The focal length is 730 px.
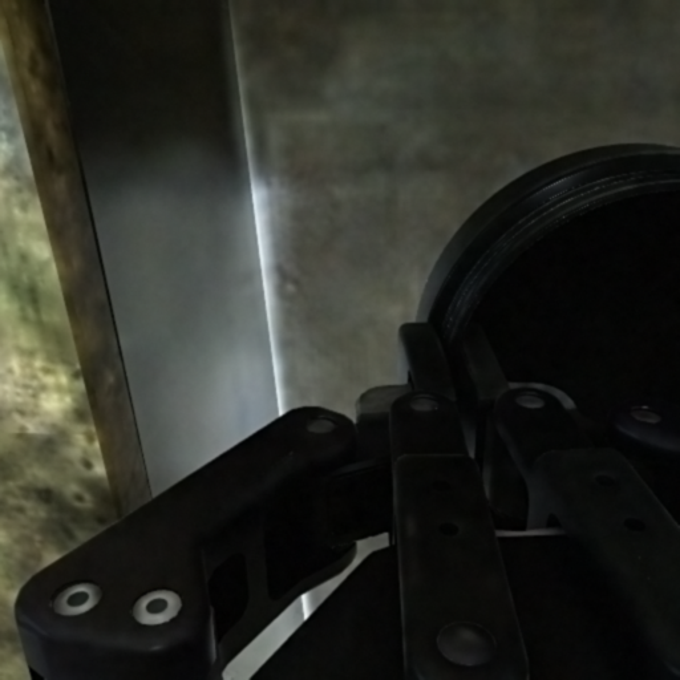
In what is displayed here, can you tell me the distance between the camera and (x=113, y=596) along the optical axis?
8.6 centimetres

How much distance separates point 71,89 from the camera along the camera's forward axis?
180 mm

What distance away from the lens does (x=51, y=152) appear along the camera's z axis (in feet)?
0.566

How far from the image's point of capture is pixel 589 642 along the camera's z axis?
8.2 cm

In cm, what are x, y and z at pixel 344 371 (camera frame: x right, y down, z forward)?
(0.2, 1.5, 34.7)

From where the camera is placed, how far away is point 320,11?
28.6cm

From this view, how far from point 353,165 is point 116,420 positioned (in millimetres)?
158

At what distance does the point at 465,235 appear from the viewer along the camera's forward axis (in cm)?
16.6

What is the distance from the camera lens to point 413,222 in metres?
0.314

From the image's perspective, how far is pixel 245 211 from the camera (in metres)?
0.306

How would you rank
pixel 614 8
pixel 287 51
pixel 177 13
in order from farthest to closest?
1. pixel 287 51
2. pixel 614 8
3. pixel 177 13

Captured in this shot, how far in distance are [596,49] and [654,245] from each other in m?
0.133

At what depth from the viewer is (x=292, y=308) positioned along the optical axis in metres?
0.339

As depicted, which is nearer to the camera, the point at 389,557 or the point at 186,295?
the point at 389,557

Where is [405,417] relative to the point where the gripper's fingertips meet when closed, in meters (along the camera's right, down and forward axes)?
(-0.012, 0.008, -0.051)

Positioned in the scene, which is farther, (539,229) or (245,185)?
(245,185)

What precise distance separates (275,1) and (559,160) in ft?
0.563

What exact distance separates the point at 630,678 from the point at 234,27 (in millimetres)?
276

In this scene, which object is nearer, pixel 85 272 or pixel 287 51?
pixel 85 272

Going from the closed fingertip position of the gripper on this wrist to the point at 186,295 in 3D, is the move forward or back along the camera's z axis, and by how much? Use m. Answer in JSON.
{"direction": "forward", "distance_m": 0.075}

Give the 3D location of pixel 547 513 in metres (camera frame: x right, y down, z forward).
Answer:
(0.029, 0.024, 0.104)

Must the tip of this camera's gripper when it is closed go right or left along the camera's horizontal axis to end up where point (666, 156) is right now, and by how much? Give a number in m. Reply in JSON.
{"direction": "right", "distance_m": 0.045}

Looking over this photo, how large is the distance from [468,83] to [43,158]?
17.7 cm

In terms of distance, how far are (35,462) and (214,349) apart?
0.085 meters

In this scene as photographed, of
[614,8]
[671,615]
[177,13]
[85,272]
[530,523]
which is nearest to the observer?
[671,615]

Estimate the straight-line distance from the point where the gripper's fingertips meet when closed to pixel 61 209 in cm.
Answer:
9.7

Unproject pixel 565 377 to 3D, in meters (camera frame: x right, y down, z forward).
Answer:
(0.058, 0.010, 0.188)
